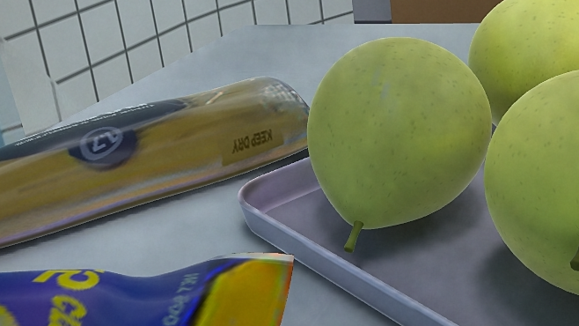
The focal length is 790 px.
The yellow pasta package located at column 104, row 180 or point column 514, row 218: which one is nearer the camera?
Point column 514, row 218.
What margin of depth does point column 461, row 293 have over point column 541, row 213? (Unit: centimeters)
5.0cm.
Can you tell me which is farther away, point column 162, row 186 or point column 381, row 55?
Point column 162, row 186.
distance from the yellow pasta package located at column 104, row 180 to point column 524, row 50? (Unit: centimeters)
20.1cm.
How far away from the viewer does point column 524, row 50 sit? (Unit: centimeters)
34.8cm.
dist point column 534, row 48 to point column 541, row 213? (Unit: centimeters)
13.4cm.
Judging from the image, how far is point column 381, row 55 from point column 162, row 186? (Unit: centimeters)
13.4cm.
